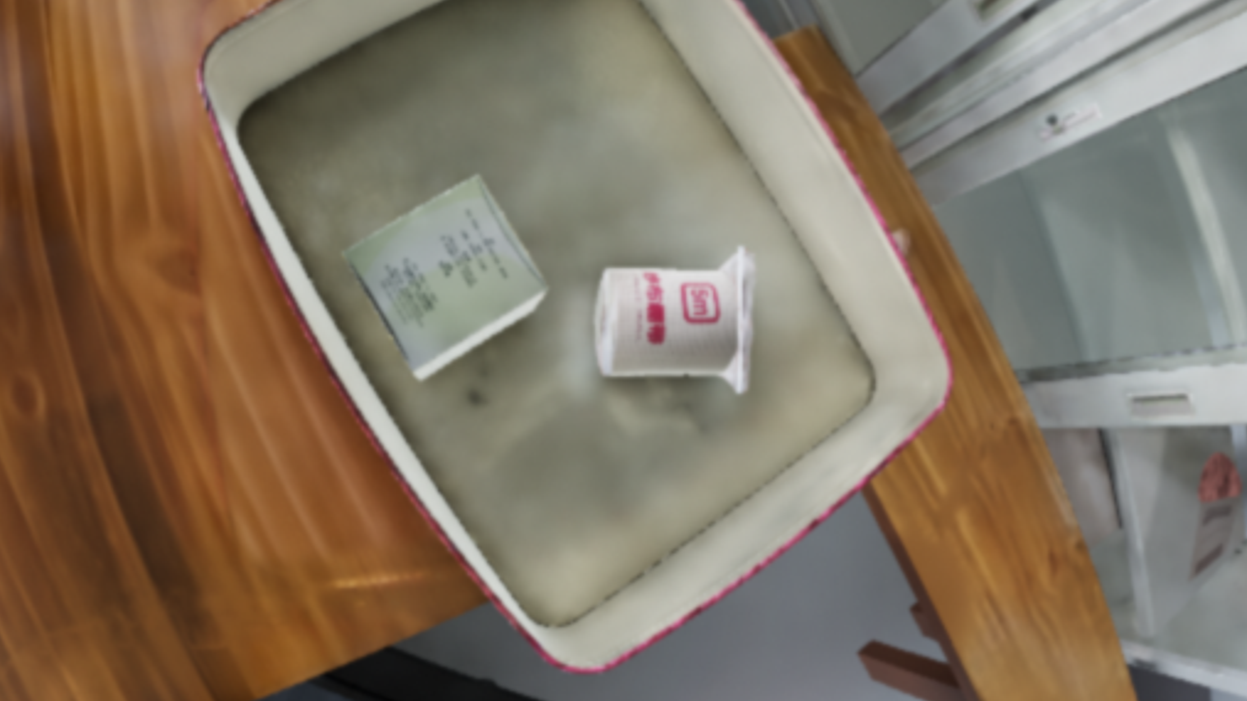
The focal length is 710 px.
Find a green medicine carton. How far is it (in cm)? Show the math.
Position in the image: (441, 296)
Edges: (378, 318), (514, 233)
Size in pixels = sqrt((514 - 378)**2 + (318 - 233)**2) = 160 px
Real size ~ 5.1 cm
Depth = focal length * real size / size in pixels = 710 * 5.1 / 160 = 22.6 cm
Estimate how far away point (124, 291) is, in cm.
22.9
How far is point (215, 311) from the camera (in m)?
0.239
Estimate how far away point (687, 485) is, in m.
0.280
